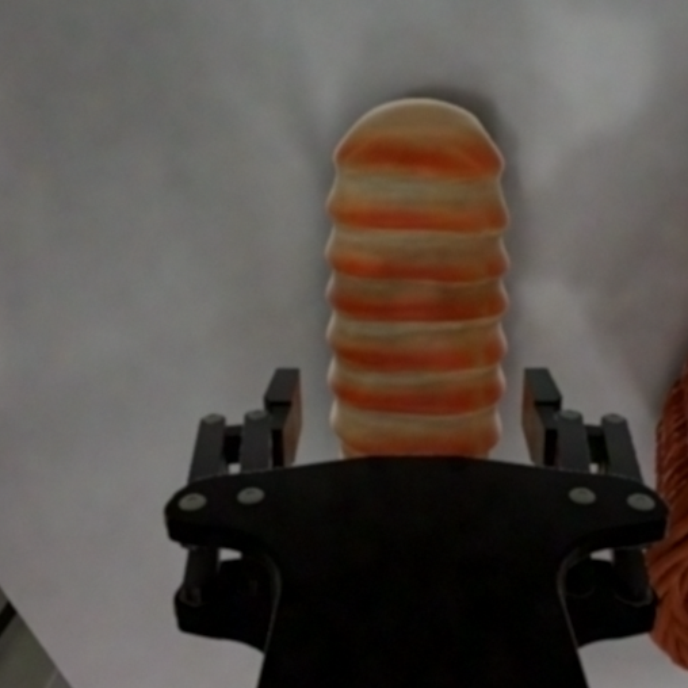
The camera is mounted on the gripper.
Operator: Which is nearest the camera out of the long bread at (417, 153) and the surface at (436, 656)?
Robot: surface at (436, 656)
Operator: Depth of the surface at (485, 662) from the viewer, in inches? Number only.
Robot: 4
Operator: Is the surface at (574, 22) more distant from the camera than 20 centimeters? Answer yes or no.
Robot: yes
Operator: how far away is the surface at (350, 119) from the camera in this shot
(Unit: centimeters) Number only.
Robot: 26
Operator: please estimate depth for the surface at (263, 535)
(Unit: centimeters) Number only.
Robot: 13
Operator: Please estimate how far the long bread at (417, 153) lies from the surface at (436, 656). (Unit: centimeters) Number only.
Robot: 16
